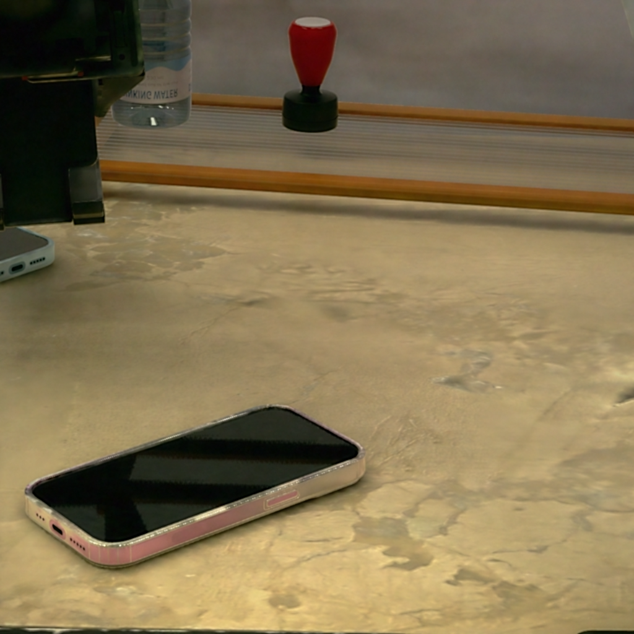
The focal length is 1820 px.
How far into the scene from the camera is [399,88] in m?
1.408

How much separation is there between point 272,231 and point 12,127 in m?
0.240

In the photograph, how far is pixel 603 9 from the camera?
1.389 metres

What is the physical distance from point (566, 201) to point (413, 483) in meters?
0.372

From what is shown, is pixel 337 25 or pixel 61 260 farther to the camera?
pixel 337 25

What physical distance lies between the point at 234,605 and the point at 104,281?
1.211 feet

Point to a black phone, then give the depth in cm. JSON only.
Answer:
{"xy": [80, 505], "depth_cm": 79.7}

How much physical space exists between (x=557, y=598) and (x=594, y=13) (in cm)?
73.1

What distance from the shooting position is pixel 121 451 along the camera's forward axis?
84.3cm

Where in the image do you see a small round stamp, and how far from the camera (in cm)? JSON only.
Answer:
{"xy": [314, 65], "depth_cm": 127.8}

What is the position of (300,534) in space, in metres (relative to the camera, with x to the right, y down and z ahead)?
(-0.007, 0.096, 0.801)

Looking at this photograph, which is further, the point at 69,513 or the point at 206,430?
the point at 206,430

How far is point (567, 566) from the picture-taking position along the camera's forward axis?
782mm

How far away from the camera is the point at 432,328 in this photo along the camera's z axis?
3.359 ft

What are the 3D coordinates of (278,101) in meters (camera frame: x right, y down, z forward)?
(-0.028, -0.160, 1.351)

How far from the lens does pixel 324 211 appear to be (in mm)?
1204

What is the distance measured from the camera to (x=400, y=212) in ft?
3.958

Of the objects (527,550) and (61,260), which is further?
(61,260)

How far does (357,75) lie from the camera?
4.604ft
